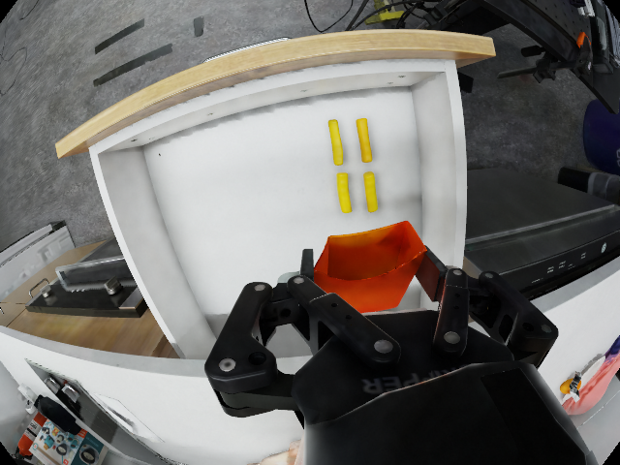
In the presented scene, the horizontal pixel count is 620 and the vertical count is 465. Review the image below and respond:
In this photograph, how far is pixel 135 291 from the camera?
1.413 ft

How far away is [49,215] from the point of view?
1.08 metres

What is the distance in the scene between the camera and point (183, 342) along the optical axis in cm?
32.4

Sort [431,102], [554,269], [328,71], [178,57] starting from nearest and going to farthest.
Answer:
[328,71], [431,102], [554,269], [178,57]

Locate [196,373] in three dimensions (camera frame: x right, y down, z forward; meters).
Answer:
(-0.129, 0.159, 0.242)

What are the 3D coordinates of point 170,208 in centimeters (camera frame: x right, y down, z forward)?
(-19.9, -3.4, 33.1)

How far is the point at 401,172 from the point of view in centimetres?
31.1

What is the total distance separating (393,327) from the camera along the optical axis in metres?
0.09

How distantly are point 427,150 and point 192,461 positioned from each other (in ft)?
2.55

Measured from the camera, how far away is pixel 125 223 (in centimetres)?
25.2

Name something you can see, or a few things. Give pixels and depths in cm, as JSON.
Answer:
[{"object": "white paper", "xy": [114, 406], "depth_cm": 30.1}]

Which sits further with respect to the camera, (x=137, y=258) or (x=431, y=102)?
(x=137, y=258)

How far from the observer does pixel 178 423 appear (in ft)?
0.97

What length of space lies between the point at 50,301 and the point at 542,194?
136.3 centimetres

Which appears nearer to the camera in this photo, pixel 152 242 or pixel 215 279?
pixel 152 242

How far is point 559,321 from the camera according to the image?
0.21 meters

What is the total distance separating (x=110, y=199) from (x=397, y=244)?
11.76 inches

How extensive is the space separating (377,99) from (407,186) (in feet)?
0.39
